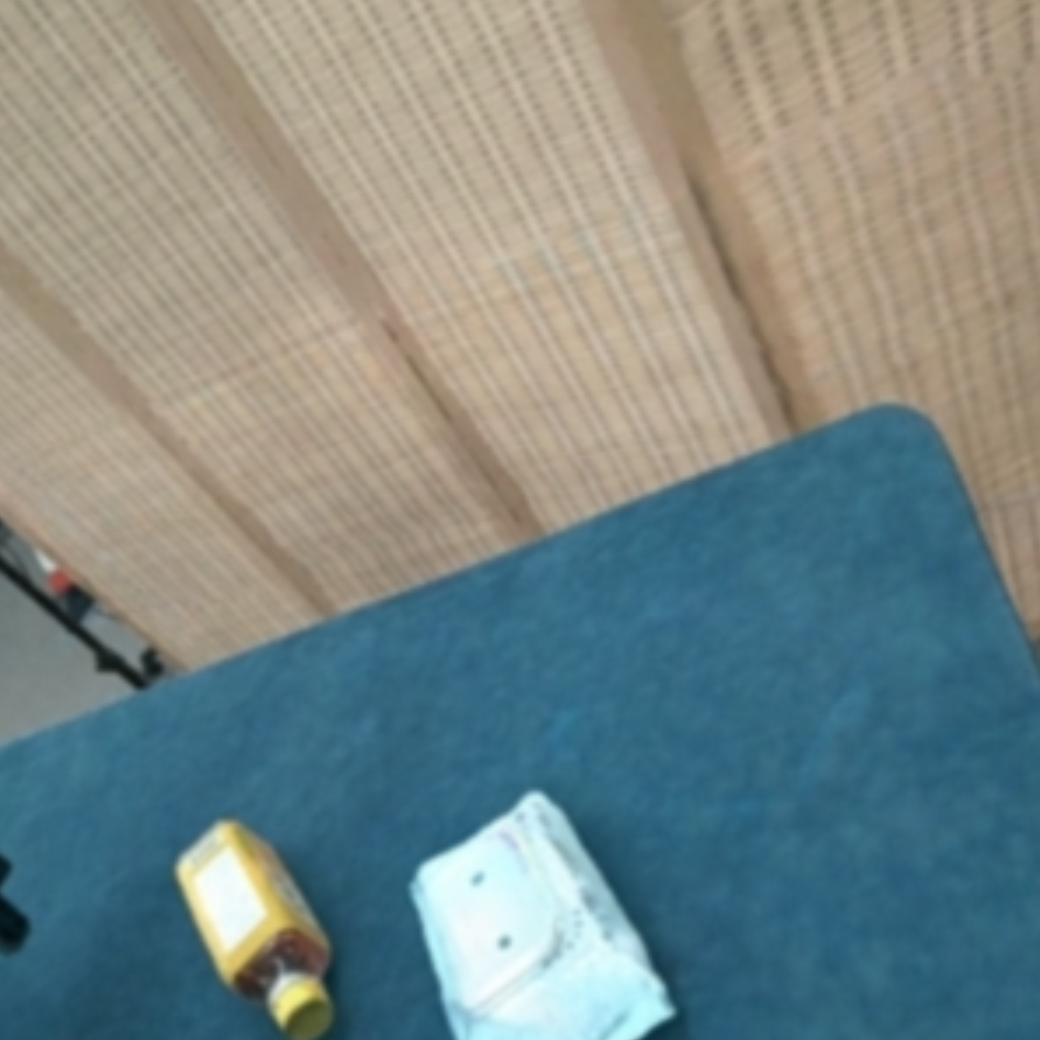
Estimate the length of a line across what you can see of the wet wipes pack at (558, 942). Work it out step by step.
True size ~ 10.8 cm
Endpoints: (447, 1011), (619, 905)
Apparent size = sqrt((619 - 447)**2 + (1011 - 905)**2) = 202 px
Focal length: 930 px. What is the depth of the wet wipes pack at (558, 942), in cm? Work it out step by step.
Depth = focal length * true size / apparent size = 930 * 10.8 / 202 = 49.7 cm
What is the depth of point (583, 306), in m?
1.15
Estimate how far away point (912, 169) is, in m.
1.03
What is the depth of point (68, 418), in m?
1.52
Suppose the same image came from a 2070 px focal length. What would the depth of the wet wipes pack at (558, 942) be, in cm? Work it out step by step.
Depth = focal length * true size / apparent size = 2070 * 10.8 / 202 = 110.7 cm
